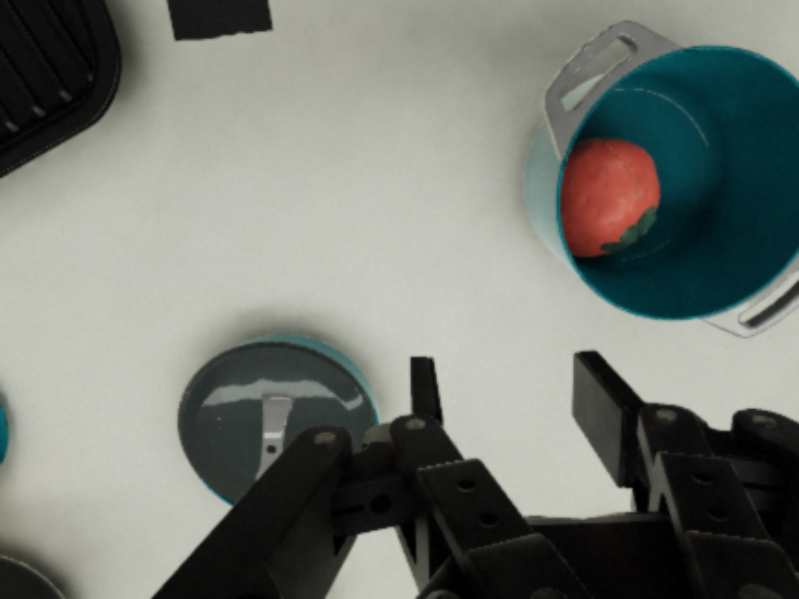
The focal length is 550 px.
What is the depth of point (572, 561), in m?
0.084
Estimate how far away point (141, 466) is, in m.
0.353
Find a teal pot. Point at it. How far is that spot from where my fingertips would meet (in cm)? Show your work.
Where the fingertips would meet: at (504, 383), depth: about 17.0 cm
Teal pot: at (762, 152), depth: about 26.2 cm
Forward = object depth - fingertip depth = 26.2 - 17.0 = 9.2 cm
Right of the fingertips: about 13.9 cm
Down from the fingertips: about -9.4 cm
Total distance = sqrt(forward^2 + right^2 + down^2) = sqrt(9.2^2 + 13.9^2 + (-9.4)^2) = 19.1 cm
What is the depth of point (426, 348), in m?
0.334
